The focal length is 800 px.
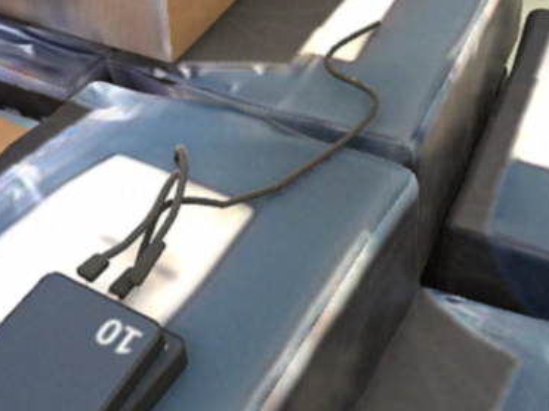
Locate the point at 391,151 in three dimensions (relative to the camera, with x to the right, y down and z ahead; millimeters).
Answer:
(76, -35, 518)

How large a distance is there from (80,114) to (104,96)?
0.025 metres

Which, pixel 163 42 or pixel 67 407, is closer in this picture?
pixel 67 407

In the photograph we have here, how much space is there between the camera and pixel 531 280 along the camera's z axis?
0.581m

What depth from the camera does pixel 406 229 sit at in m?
0.501

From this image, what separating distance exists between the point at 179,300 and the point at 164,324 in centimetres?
1.7

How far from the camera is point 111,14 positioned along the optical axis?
0.572 meters

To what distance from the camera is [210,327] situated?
1.350 feet

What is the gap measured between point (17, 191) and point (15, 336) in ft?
0.426

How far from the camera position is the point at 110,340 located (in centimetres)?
36.6

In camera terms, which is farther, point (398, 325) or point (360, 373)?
point (398, 325)

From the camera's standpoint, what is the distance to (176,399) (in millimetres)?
381

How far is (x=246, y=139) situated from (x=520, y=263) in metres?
0.221

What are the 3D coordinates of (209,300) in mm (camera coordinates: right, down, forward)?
(-35, 50, 424)

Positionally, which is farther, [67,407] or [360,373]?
[360,373]

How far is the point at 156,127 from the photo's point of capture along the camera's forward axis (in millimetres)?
523

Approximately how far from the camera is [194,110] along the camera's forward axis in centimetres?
52.9

